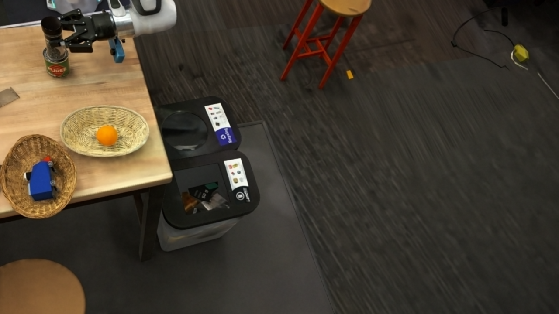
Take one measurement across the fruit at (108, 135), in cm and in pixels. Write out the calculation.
Actual size ~ 5.8 cm
Opposite edges: (96, 135), (117, 135)
Apparent size = 117 - 96 = 21 px
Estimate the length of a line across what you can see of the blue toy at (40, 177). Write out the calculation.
Actual size ~ 9.7 cm
Opposite edges: (37, 163), (47, 199)
Apparent size = sqrt((47 - 37)**2 + (199 - 163)**2) = 37 px
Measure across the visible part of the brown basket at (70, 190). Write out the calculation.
Actual size ~ 21.1 cm
Opposite edges: (9, 150), (65, 205)
Apparent size = sqrt((65 - 9)**2 + (205 - 150)**2) = 78 px
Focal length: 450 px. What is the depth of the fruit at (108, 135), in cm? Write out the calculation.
Distance = focal length * actual size / apparent size = 450 * 5.8 / 21 = 124.3 cm
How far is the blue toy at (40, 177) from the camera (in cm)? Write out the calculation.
Distance = focal length * actual size / apparent size = 450 * 9.7 / 37 = 118.0 cm
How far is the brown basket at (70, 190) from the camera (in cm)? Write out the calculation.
Distance = focal length * actual size / apparent size = 450 * 21.1 / 78 = 121.7 cm
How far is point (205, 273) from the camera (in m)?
2.22
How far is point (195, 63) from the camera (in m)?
2.76
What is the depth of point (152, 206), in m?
1.52
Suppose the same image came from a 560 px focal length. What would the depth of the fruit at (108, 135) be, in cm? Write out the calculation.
Distance = focal length * actual size / apparent size = 560 * 5.8 / 21 = 154.7 cm
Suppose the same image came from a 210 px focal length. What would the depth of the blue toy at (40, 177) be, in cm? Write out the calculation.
Distance = focal length * actual size / apparent size = 210 * 9.7 / 37 = 55.1 cm
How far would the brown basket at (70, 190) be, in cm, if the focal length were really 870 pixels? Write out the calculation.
Distance = focal length * actual size / apparent size = 870 * 21.1 / 78 = 235.3 cm
